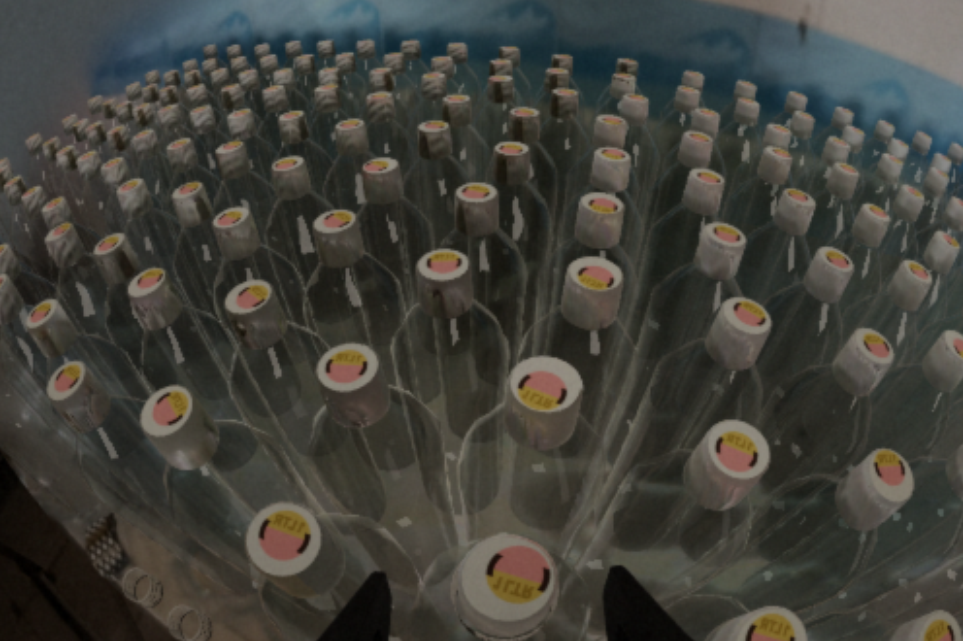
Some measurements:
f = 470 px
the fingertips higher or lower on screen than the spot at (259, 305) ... lower
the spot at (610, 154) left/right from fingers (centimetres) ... right 8.9
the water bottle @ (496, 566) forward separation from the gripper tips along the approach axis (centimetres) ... 1.2
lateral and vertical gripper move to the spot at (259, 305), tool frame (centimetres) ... left 11.3 / up 2.5
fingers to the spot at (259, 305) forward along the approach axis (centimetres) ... 12.5
